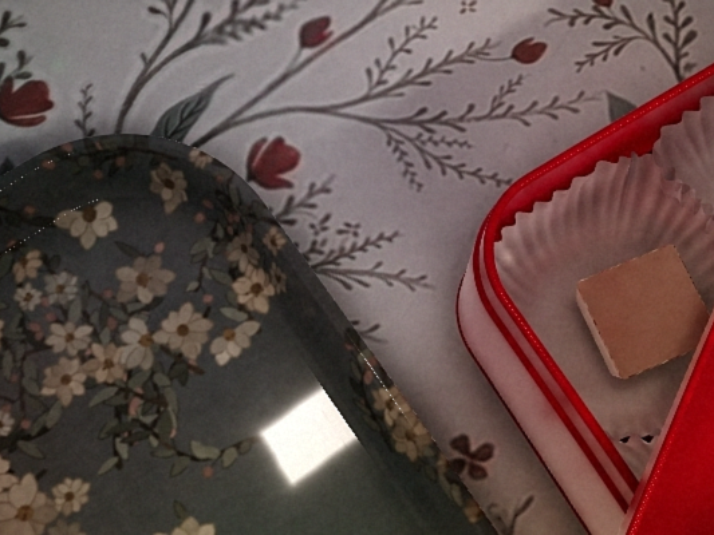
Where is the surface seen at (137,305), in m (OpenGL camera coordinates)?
(-0.058, -0.010, -0.259)

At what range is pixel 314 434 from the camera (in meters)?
0.25

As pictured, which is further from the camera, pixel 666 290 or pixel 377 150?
pixel 377 150

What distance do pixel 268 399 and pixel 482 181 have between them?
0.276ft

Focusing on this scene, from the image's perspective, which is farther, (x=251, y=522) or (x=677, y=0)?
(x=677, y=0)

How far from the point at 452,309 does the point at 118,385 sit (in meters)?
0.09

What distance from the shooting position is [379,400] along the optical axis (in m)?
0.24

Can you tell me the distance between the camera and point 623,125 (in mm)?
211

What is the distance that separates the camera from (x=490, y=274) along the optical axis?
20.3 centimetres

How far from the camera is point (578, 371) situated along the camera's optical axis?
0.26m

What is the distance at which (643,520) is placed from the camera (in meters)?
0.19

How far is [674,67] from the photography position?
10.99 inches

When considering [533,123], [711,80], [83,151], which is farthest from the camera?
[533,123]

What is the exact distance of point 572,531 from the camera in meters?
0.25

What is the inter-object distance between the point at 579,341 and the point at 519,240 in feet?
0.11

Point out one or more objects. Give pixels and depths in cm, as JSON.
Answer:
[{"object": "white chocolate block", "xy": [642, 290], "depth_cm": 24.5}]

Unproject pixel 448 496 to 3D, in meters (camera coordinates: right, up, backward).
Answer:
(0.022, -0.055, -0.233)

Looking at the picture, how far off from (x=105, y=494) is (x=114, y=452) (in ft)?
0.03
